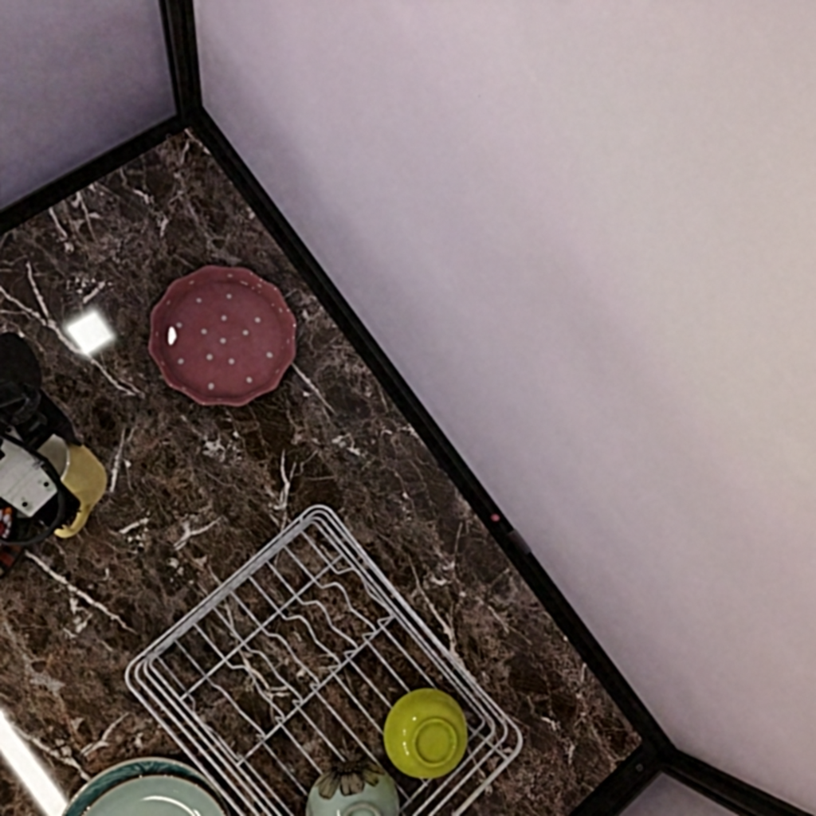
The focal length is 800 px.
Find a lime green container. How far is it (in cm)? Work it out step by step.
Position in the image: (429, 739)
Opposite edges: (384, 733), (466, 733)
Apparent size = 466 - 384 = 82 px
Real size: about 10.8 cm
Depth = focal length * real size / apparent size = 800 * 10.8 / 82 = 105.4 cm
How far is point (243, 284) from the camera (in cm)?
112.8
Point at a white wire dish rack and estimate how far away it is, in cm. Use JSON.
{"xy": [508, 760], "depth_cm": 99.6}
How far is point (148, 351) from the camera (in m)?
1.10
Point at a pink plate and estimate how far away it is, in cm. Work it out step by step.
Position in the image: (201, 332)
Opposite edges: (150, 333), (294, 337)
Apparent size = sqrt((294 - 150)^2 + (337 - 333)^2) = 144 px
Real size: about 19.2 cm
Depth = focal length * real size / apparent size = 800 * 19.2 / 144 = 106.7 cm
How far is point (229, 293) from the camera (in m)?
1.12
